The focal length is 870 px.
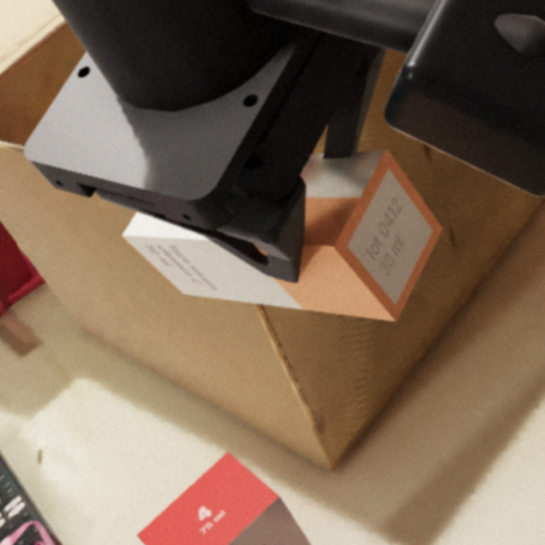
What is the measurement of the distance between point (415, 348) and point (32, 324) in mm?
389

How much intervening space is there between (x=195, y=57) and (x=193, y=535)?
246 mm

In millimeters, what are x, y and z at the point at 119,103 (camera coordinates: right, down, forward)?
(-41, -45, 236)

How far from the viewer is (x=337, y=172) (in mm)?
297

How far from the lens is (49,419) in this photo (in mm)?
701

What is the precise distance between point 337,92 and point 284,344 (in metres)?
0.262

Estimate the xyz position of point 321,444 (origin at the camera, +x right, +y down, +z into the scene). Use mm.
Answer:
(31, 108, 541)

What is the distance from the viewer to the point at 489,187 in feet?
2.000

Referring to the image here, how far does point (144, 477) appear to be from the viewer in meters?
0.615

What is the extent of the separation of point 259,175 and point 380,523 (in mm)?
346

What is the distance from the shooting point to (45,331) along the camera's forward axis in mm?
794

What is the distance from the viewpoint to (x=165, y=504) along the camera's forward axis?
58.9 centimetres

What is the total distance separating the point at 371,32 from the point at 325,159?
108mm

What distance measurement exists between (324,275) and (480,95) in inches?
4.77

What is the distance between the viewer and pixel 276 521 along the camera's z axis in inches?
15.45

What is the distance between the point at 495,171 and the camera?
0.196 meters

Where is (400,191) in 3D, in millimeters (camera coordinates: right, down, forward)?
(42, -27, 295)

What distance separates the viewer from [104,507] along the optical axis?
0.608 meters
